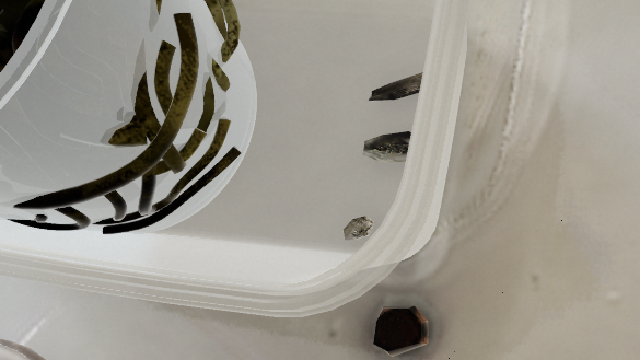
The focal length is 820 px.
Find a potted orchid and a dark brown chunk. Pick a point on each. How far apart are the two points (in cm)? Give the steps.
Potted orchid: at (188, 80), depth ≈ 20.2 cm
Dark brown chunk: at (398, 323), depth ≈ 23.8 cm
Gap across the image ≈ 8.2 cm
Depth gap = 23.8 - 20.2 = 3.6 cm
Total distance = √(gap across the image² + depth gap²) = √(8.2² + 3.6²) = 9.0 cm
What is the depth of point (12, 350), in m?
0.198
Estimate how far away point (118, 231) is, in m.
0.241
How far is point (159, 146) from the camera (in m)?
0.204
